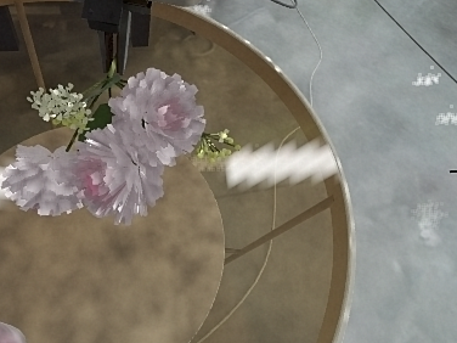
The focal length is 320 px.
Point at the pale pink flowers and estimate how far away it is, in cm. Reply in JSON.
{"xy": [164, 119], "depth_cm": 22.1}
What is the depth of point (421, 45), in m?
1.461
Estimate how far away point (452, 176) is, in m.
1.046
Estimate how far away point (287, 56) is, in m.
1.249
